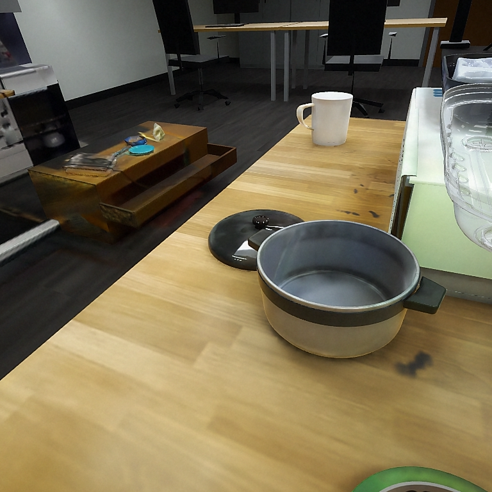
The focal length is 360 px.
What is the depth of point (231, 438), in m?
0.231
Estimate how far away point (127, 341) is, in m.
0.302
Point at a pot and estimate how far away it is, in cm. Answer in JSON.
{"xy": [314, 296], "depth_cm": 33.4}
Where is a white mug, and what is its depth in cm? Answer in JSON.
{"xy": [332, 116], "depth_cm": 64.3}
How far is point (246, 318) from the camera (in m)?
0.318
